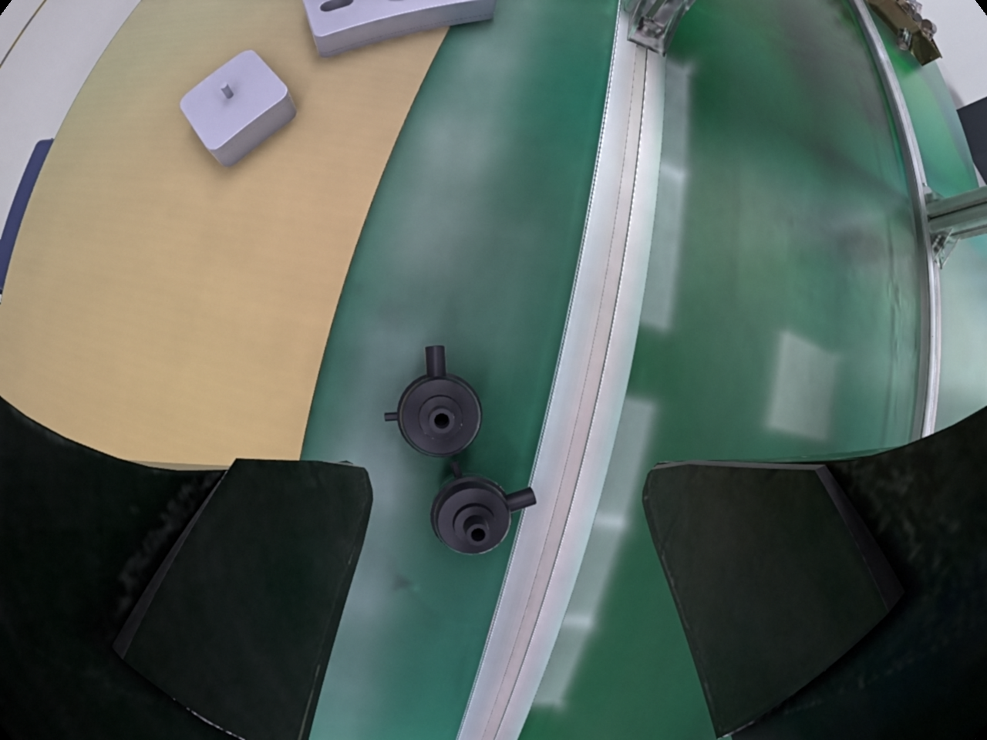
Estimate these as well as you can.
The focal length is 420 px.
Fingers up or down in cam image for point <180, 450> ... down
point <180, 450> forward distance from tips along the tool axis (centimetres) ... 5.9
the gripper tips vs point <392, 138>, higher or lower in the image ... lower
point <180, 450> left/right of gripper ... left
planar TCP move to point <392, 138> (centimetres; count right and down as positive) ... (-5.6, -7.3)
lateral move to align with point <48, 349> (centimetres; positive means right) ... -28.1
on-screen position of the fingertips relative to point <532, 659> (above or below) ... above
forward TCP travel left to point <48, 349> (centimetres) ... 7.1
